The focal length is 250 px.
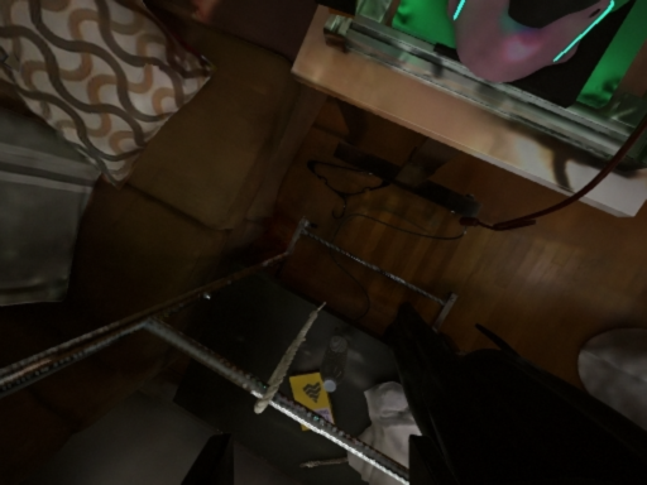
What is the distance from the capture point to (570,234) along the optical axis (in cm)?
105.0

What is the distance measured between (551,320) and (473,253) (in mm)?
436

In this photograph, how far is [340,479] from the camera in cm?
79.9

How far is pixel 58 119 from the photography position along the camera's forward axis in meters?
0.65

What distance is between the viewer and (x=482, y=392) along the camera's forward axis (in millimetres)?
473

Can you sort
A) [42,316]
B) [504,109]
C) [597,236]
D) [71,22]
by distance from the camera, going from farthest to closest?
[597,236] → [42,316] → [71,22] → [504,109]

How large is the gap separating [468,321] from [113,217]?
1460 mm

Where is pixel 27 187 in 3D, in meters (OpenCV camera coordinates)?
(-0.839, -0.156, 0.709)

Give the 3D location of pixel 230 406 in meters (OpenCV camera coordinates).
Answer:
(-0.311, 0.548, 0.839)

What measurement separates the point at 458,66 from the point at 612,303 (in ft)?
4.31

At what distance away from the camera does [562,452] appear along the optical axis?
33.7 centimetres

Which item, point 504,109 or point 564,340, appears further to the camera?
point 564,340

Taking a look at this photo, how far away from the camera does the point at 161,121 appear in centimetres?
70.7

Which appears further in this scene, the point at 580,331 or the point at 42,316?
the point at 580,331

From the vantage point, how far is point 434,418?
1.344 feet

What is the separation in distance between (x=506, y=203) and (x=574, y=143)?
0.79 meters

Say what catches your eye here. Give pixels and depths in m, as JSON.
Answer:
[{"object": "white rope", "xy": [277, 380], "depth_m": 0.353}, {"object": "metal clothes stand", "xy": [135, 322], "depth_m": 0.358}, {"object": "water bottle", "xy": [334, 354], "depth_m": 0.648}]

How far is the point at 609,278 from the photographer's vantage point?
1.04 meters
